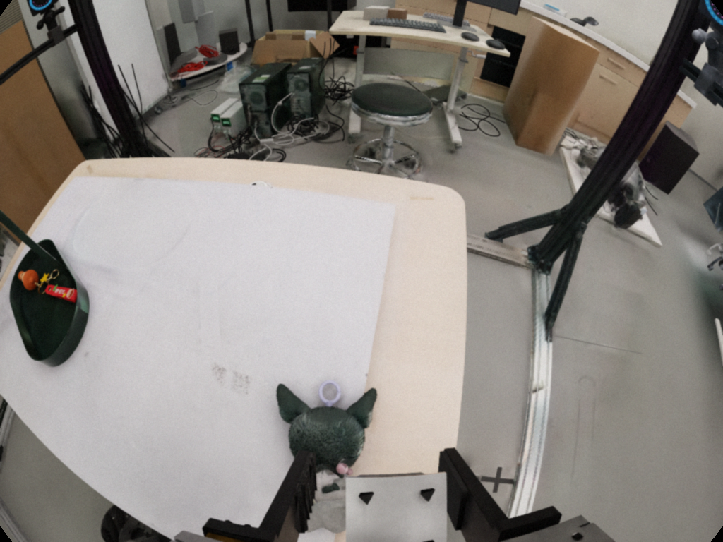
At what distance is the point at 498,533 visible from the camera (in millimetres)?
72

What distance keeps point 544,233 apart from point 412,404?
1293mm

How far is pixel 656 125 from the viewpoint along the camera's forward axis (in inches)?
19.70

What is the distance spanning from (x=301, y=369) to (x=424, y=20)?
1.741m

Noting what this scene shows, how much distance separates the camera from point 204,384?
296 millimetres

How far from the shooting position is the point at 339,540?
230mm

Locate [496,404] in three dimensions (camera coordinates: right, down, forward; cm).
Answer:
(44.4, 43.7, 86.9)

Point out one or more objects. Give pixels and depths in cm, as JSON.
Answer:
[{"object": "cowboy keychain", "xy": [27, 276], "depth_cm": 31.0}]

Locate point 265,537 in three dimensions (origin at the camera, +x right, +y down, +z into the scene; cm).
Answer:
(-3.3, 9.2, 7.3)

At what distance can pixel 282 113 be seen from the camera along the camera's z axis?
157.6cm

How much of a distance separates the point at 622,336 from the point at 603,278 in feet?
0.988

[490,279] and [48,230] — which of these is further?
[490,279]

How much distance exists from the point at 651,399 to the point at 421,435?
1.379 meters

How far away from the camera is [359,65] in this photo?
4.720 ft

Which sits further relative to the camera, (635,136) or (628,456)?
(628,456)

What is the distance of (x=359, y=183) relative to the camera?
49.6 centimetres

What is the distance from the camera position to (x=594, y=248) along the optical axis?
124.2cm

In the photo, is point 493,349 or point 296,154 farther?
point 296,154
